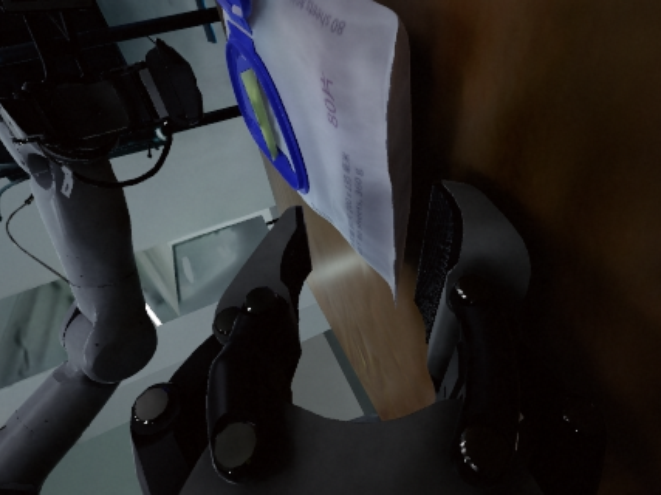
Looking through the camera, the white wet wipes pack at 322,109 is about 12.6 centimetres away.
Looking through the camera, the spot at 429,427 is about 6.5 centimetres away.
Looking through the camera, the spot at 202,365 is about 9.1 centimetres away.
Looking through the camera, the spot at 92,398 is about 53.6 centimetres away.
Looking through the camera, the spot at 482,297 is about 7.5 centimetres away.
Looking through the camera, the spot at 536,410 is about 7.7 centimetres away.
